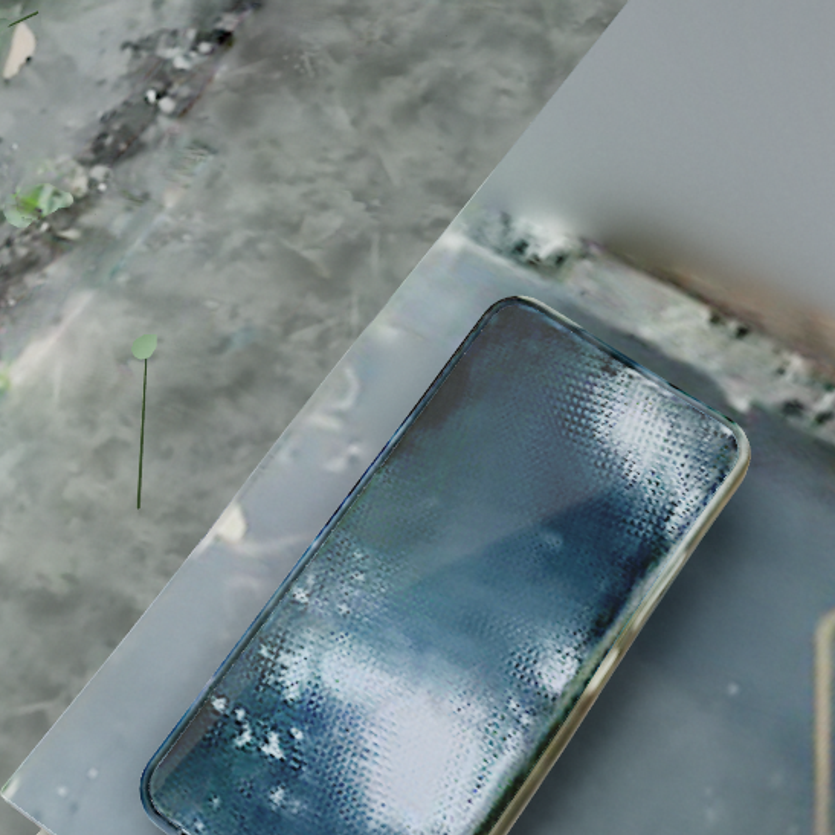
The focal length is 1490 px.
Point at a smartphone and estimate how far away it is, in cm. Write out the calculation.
Position in the image: (506, 452)
Edge pixels: (314, 538), (581, 723)
Size in the image = √((581 - 314)² + (723 - 538)²) = 325 px
True size ≈ 7.8 cm
Depth = focal length · true size / size in the image = 1490 · 7.8 / 325 = 35.8 cm
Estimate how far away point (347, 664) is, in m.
0.35
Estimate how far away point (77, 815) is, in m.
0.36
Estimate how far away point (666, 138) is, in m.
0.42
